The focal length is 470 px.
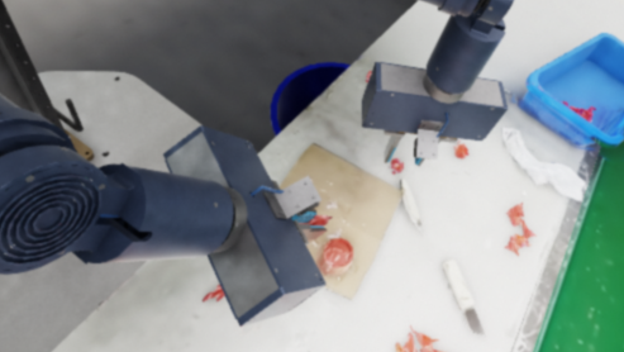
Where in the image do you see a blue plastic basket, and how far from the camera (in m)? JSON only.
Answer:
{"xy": [591, 66], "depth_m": 0.847}

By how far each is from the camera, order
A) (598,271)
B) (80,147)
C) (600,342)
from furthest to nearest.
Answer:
(80,147), (598,271), (600,342)

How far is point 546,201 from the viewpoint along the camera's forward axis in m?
0.691

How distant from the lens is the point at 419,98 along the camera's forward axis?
0.508m

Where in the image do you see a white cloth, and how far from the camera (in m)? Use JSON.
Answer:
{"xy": [520, 155], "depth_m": 0.713}

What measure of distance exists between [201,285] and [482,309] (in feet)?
1.114

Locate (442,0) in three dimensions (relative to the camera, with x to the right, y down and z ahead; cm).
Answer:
(11.4, -15.3, 38.5)

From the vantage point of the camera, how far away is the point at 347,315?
0.589 m

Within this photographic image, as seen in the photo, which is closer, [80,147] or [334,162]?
[334,162]

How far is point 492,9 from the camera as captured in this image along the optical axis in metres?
0.376

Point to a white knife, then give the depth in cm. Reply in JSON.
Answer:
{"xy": [453, 272], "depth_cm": 61.6}

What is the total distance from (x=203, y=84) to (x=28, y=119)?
4.715ft

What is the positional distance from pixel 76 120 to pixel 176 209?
2.537 ft

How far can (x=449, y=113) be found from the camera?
0.529 m

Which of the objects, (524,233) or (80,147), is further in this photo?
(80,147)

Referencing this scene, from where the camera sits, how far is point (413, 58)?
0.792m

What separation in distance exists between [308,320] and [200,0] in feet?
5.151

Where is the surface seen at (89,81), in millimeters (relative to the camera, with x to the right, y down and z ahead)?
(-465, -218, 1163)

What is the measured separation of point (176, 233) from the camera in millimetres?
334

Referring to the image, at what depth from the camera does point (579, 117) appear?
0.684 metres
